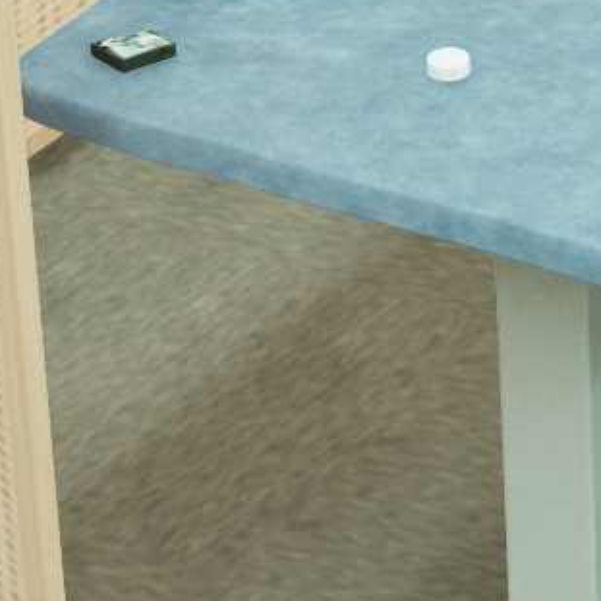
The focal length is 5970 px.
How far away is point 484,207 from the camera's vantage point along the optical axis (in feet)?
14.180

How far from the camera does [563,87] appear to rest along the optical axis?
4470 millimetres

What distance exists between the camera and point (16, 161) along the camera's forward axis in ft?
13.798

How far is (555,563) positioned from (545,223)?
0.461 metres

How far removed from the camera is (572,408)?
4.592m

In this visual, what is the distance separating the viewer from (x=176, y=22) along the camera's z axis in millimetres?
4592

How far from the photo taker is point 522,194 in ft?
14.226

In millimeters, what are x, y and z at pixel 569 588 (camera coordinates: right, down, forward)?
(211, 226, 4682)

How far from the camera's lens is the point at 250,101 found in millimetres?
4477

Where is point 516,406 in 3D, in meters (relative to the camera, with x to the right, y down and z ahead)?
(0.168, 0.082, 4.621)

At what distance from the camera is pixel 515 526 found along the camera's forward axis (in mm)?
4681

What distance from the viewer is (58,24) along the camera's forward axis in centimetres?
588.1

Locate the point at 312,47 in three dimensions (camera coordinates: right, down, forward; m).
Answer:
(0.009, -0.193, 4.546)
